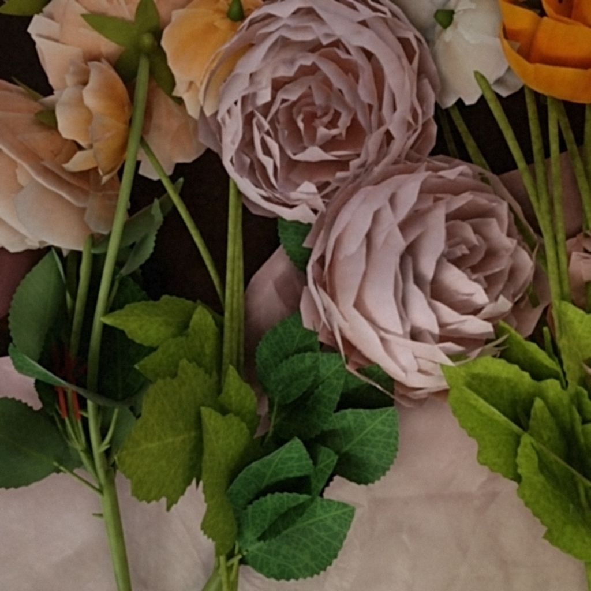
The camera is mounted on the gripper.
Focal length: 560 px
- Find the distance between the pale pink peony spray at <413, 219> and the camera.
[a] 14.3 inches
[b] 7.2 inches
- b
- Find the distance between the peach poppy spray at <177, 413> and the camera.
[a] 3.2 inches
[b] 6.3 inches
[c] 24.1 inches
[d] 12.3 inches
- b
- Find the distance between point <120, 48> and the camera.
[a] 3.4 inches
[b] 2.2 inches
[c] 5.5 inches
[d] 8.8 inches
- d
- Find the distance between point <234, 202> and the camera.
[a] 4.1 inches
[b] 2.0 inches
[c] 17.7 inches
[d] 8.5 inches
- d
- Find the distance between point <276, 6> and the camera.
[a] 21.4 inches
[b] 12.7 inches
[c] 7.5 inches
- c
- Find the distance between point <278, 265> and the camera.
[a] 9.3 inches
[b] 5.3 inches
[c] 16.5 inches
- a
